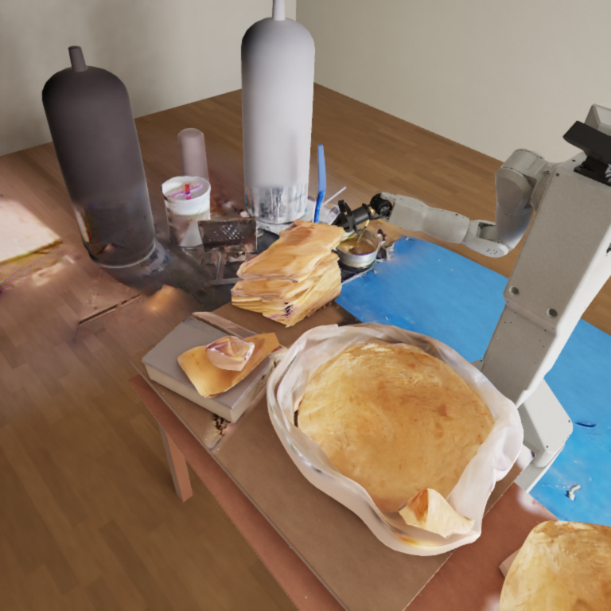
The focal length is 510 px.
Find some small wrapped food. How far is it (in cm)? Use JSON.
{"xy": [232, 349], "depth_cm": 154.2}
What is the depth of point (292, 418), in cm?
147.1
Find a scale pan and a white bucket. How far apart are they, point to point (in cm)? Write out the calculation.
Scale pan: pixel (160, 357), depth ≈ 157.2 cm
White bucket: pixel (188, 212), depth ≈ 326.2 cm
Gap in the image plane ≈ 81.0 cm
Depth gap = 326.2 − 157.2 = 169.0 cm
Distance = √(gap in the image plane² + depth gap²) = √(81.0² + 169.0²) = 187.4 cm
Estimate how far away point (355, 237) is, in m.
3.448
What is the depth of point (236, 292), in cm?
185.6
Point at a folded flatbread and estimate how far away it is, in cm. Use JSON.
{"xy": [301, 255], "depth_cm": 181.9}
